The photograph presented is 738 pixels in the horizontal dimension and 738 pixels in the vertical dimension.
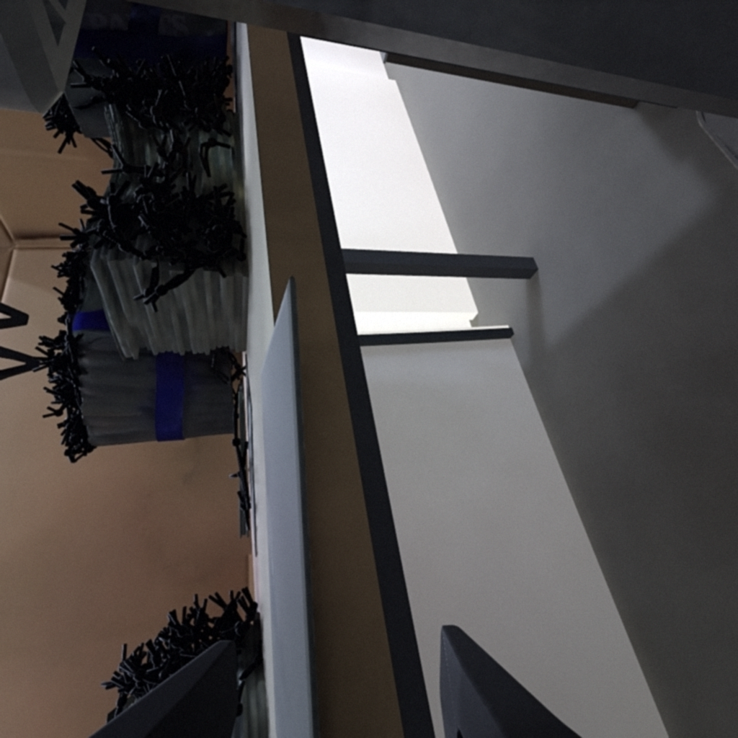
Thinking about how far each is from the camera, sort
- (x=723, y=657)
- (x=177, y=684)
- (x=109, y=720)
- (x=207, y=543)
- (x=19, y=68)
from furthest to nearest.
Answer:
1. (x=723, y=657)
2. (x=207, y=543)
3. (x=109, y=720)
4. (x=19, y=68)
5. (x=177, y=684)

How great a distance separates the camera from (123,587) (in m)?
0.618

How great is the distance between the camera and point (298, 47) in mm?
479

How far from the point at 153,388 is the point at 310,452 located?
1.384 feet

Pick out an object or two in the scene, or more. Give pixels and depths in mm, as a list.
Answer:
- single flat bag (282, 390): 127 mm

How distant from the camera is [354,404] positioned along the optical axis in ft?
0.936

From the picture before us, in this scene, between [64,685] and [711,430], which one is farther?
[711,430]

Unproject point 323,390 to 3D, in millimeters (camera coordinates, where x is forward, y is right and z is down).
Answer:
(167, -17, 8)

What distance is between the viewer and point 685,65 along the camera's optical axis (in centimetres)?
14.1

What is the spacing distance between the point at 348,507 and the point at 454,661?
8.6cm

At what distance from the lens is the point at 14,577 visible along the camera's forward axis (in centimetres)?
60.7

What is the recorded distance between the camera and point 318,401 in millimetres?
164

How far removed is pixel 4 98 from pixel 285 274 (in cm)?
10.5

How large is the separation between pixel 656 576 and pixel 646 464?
0.696ft

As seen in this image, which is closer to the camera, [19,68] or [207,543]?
[19,68]

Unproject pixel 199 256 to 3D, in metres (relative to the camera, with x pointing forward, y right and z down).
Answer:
(0.336, -0.132, -0.088)

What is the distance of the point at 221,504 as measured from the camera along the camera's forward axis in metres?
0.691

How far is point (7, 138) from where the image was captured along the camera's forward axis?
2.257ft
